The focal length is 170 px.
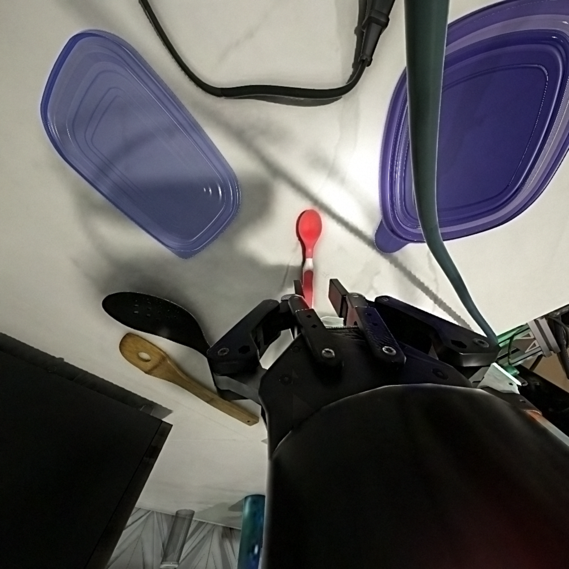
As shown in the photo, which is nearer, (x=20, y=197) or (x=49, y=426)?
(x=20, y=197)

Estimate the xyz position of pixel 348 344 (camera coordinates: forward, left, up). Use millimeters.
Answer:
(82, -31, -29)

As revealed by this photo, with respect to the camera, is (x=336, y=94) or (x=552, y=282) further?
(x=552, y=282)

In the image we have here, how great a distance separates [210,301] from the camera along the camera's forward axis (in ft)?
0.749

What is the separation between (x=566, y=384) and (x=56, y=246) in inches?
57.14

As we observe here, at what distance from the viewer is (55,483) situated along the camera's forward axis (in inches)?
7.80

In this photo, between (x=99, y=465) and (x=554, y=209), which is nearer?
(x=554, y=209)

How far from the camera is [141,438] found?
27.2cm

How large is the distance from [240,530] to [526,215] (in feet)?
4.686

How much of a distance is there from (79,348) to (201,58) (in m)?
0.394

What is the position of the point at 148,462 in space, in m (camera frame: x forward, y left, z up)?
(0.262, 0.212, -0.278)

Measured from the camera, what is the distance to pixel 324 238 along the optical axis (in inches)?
7.66

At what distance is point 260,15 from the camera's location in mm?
122

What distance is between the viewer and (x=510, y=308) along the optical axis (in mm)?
248

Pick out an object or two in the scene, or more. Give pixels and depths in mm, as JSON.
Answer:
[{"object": "red spoon", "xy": [308, 223], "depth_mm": 184}, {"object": "black slotted spoon", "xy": [187, 335], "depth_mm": 244}, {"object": "light wooden utensil", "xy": [130, 348], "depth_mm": 256}, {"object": "black power cord", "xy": [378, 12], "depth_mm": 114}, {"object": "blue lid", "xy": [112, 112], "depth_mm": 140}]

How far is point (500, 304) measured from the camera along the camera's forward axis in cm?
24.5

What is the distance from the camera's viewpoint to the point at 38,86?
135 mm

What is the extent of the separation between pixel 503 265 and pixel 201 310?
403 mm
